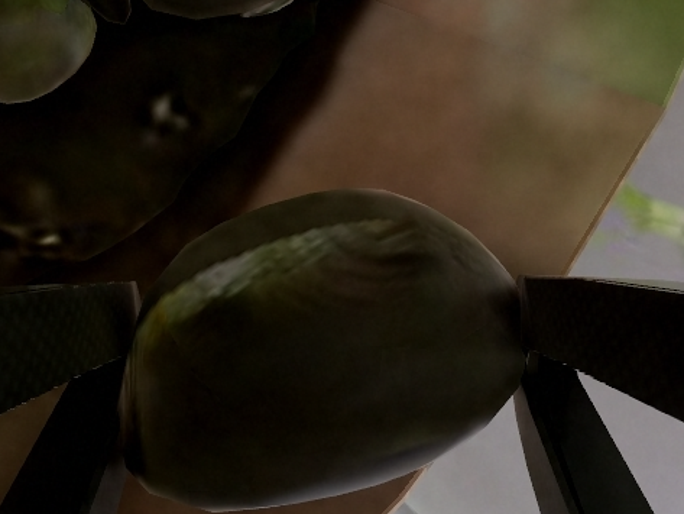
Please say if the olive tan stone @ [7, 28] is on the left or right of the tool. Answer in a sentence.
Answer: For alignment with the olive tan stone @ [7, 28], the direction of travel is left.
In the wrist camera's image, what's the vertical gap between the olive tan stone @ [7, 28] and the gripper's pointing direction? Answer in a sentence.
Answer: Viewed through the wrist-mounted camera, the olive tan stone @ [7, 28] is displaced vertically from the gripper's boresight by 4.0 cm up.
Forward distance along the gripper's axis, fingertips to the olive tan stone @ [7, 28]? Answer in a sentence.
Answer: For the fingertips to be even with the olive tan stone @ [7, 28], the arm must advance 1.7 cm.
